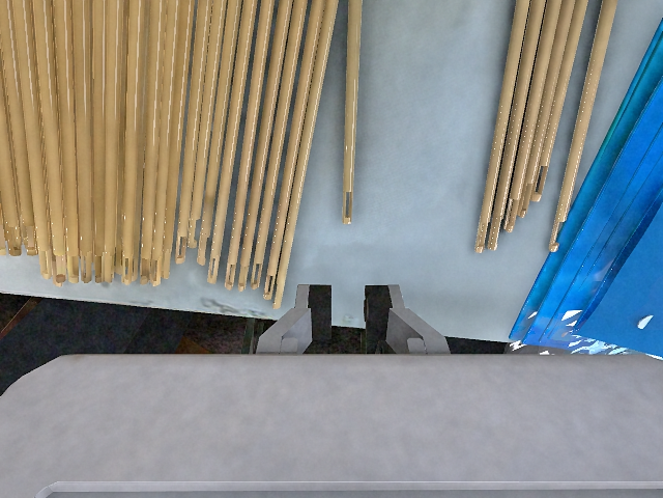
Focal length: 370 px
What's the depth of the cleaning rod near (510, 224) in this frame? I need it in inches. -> It's about 8.9 in away.
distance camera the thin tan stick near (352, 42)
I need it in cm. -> 17.0 cm.
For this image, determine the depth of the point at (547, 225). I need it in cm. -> It's about 23.1 cm away.
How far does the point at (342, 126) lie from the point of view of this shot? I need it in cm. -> Maybe 19.9 cm.
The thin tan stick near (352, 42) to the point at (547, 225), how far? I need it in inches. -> The distance is about 6.4 in.
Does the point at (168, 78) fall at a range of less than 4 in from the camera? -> no
